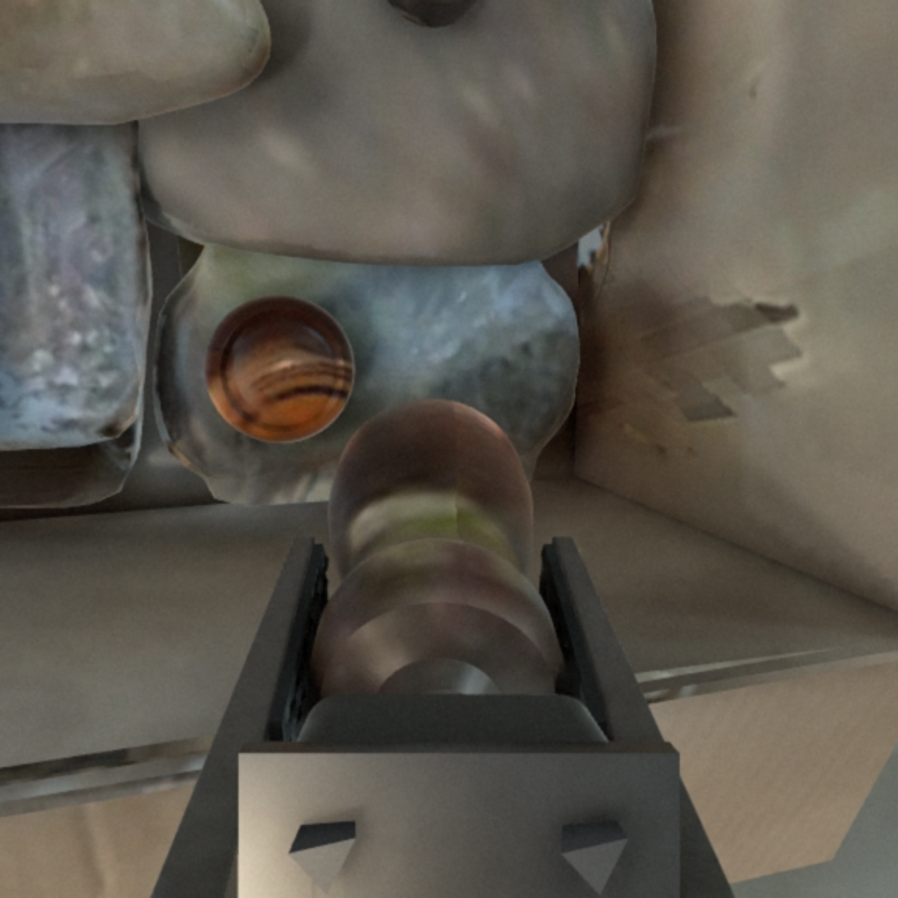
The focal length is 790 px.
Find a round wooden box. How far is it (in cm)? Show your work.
Location: (290, 345)
Opposite edges: (204, 368), (355, 368)
Size in pixels = 355 − 204 = 151 px
True size ≈ 6.7 cm
Depth = focal length × true size ÷ size in pixels = 790 × 6.7 ÷ 151 = 35.1 cm
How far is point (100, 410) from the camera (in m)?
0.34
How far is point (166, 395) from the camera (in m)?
0.38
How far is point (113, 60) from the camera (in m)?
0.27
